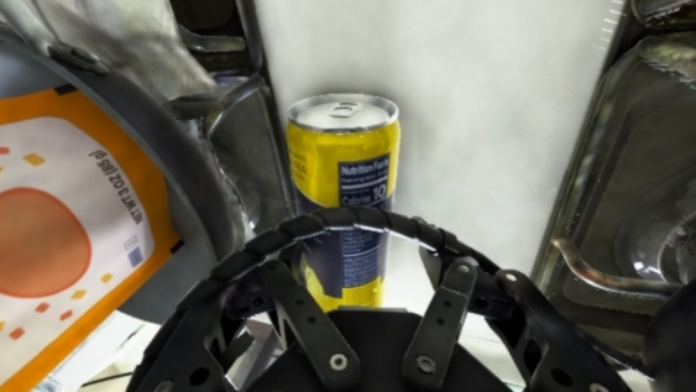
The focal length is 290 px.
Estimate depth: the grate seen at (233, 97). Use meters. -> 0.156 m.
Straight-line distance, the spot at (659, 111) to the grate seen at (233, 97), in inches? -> 8.7 in.
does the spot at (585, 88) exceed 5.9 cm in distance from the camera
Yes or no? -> Yes.
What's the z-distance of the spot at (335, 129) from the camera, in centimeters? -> 11.9 cm.
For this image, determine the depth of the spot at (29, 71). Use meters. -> 0.163 m.
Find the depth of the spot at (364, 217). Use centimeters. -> 13.1 cm.
